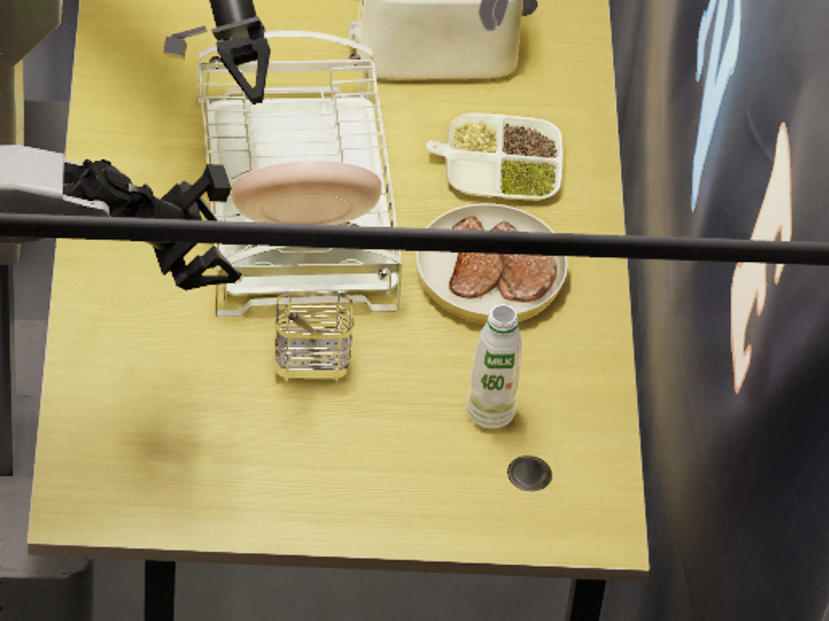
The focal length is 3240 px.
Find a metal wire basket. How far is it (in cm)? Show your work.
Position in the image: (292, 354)
Opposite edges: (314, 291), (314, 378)
Size in pixels = 378 - 291 = 87 px
Actual size ≈ 11.7 cm
Depth = focal length × actual size / size in pixels = 3240 × 11.7 / 87 = 435.7 cm
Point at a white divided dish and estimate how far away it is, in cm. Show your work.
Position in the image: (478, 169)
Opposite edges: (430, 151), (561, 160)
Size in pixels = √((561 - 430)² + (160 - 151)²) = 131 px
Actual size ≈ 19.0 cm
Depth = focal length × actual size / size in pixels = 3240 × 19.0 / 131 = 469.9 cm
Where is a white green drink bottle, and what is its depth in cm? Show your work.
Position in the image: (491, 401)
Opposite edges: (473, 363), (519, 368)
Size in pixels = √((519 - 473)² + (368 - 363)²) = 46 px
Actual size ≈ 6.1 cm
Depth = focal length × actual size / size in pixels = 3240 × 6.1 / 46 = 429.7 cm
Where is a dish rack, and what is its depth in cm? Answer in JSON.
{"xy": [288, 66], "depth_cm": 468.0}
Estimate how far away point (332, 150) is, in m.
4.655
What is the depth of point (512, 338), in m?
4.217
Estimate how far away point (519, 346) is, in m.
4.241
